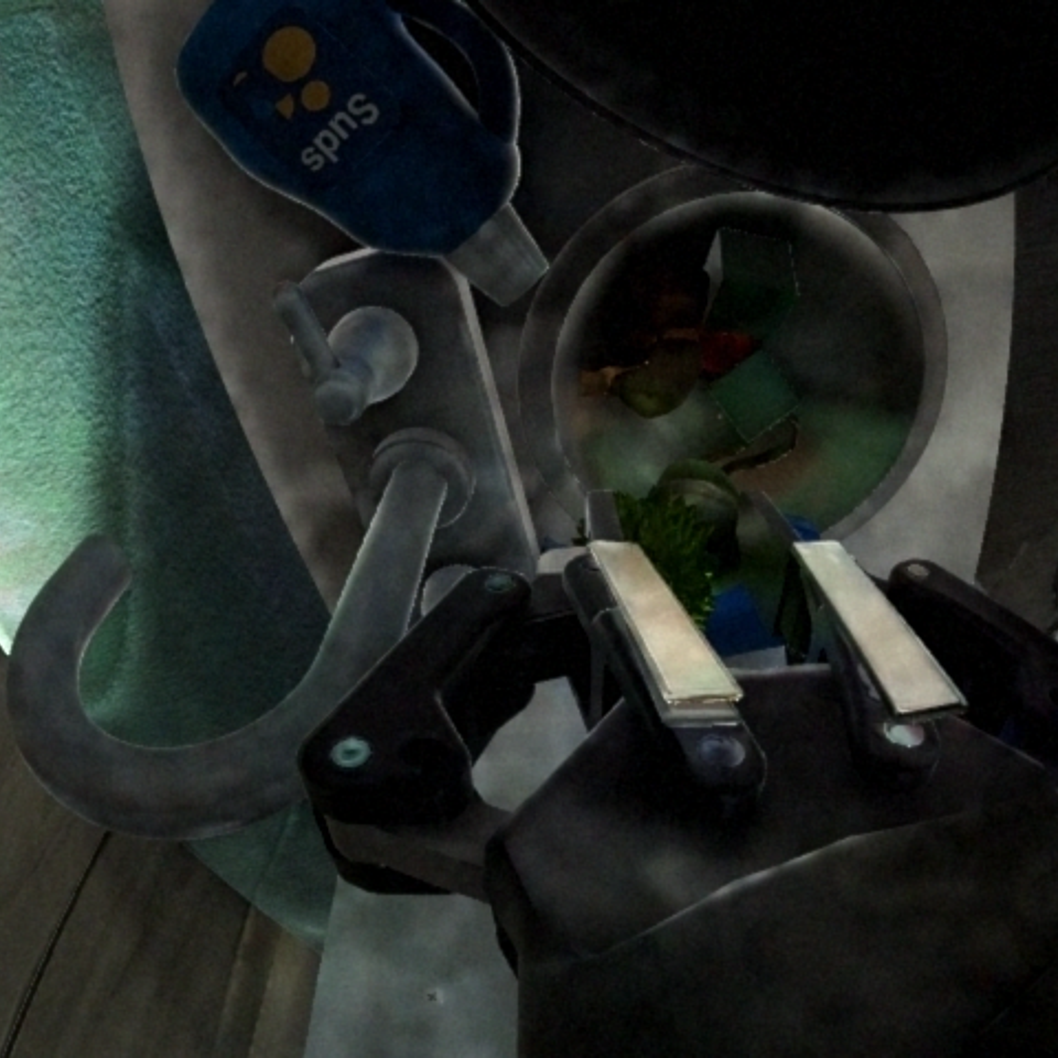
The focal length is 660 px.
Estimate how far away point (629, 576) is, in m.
0.110
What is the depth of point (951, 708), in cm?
6.8
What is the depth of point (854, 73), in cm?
13.4
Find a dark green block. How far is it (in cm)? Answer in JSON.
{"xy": [763, 300], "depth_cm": 22.7}
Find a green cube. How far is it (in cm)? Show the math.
Position in the image: (752, 389)
Opposite edges: (733, 368), (775, 423)
Apparent size = sqrt((775 - 733)**2 + (423 - 368)**2) = 69 px
Real size ~ 2.9 cm
Distance = focal length * real size / apparent size = 660 * 2.9 / 69 = 27.7 cm
